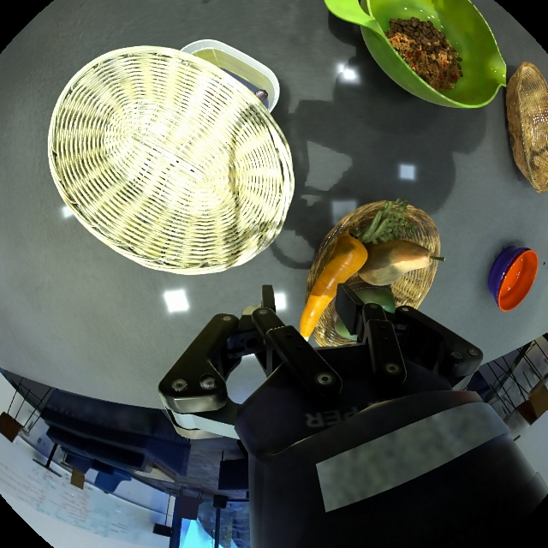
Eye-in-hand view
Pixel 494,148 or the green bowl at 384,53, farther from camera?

Pixel 494,148.

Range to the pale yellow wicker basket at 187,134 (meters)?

0.182 meters.

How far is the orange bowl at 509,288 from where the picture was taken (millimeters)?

355 millimeters.

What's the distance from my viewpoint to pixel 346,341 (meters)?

0.344 meters.

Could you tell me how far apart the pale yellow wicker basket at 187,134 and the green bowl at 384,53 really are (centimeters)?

20.5 centimeters.

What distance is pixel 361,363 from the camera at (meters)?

0.087 meters.

